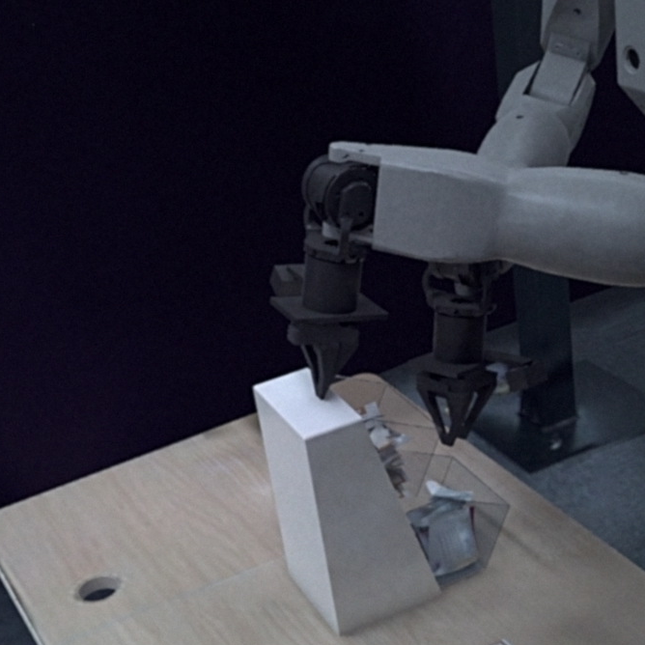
depth to the white organizer at pixel (352, 506) (feet) = 4.6
depth to the spot at (434, 57) (feet) = 10.0
depth to the spot at (316, 365) (feet) = 4.6
depth to the spot at (154, 76) (feet) = 8.9
depth to the spot at (202, 158) (feet) = 9.2
depth to the spot at (150, 196) (feet) = 9.1
